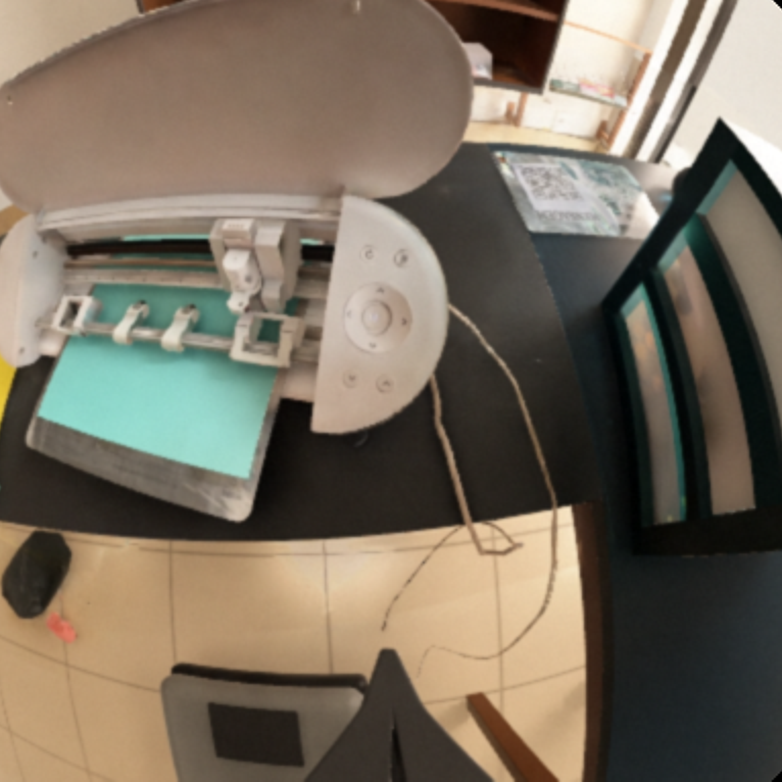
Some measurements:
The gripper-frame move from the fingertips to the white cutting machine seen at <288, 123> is 0.055 metres to the left, 0.223 metres up and 0.131 metres forward.
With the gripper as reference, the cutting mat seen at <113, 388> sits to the left.
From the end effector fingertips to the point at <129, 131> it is 0.332 metres.
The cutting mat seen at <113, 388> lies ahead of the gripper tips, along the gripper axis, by 0.158 metres.
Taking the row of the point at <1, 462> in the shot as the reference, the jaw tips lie below it.
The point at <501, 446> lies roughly 0.194 metres from the fingertips.
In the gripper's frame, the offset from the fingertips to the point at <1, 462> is 0.384 metres to the left, 0.017 metres down and 0.148 metres forward.
